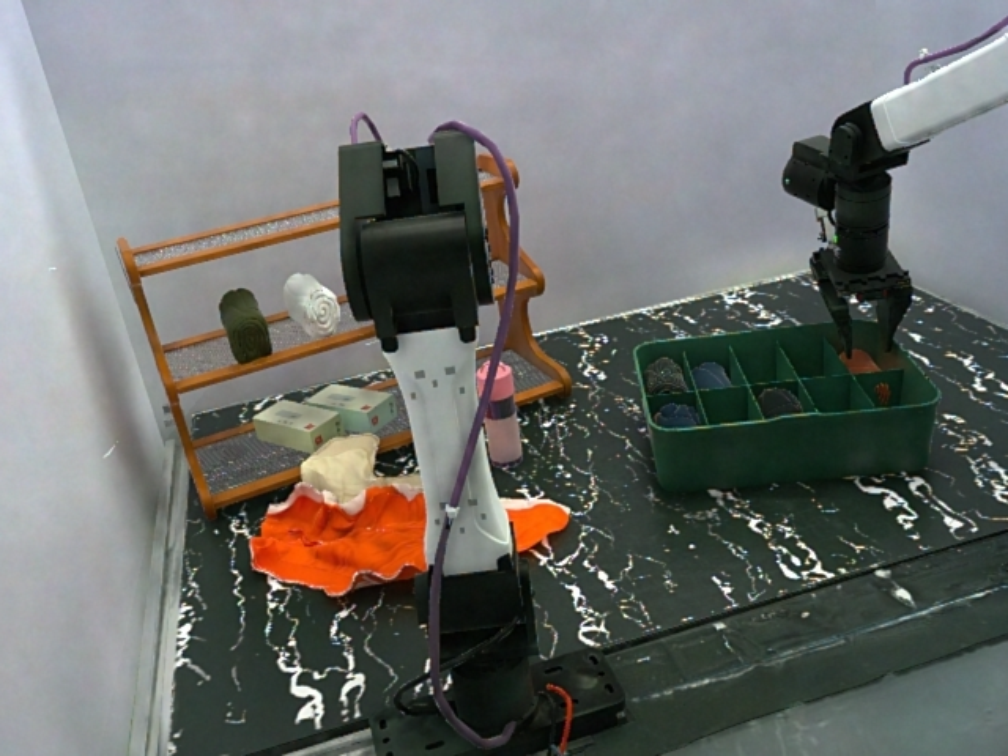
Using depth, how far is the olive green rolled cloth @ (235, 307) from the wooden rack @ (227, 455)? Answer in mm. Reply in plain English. About 205 millimeters.
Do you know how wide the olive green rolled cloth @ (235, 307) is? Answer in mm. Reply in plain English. About 49 millimeters across.
